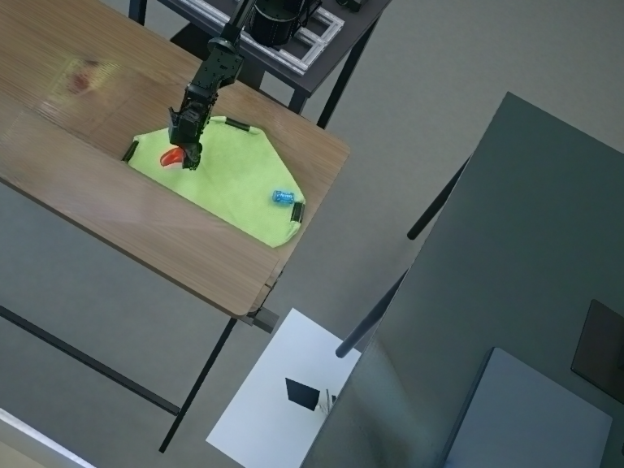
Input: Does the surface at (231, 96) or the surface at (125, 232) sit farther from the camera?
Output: the surface at (231, 96)
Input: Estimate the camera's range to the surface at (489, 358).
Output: 1.26m
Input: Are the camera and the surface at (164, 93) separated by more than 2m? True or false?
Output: false
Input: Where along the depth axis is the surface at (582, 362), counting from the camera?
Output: 1.33m
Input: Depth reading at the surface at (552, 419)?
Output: 1.22m
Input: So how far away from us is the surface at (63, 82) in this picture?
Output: 1.21m
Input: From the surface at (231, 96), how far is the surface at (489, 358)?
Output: 0.70m
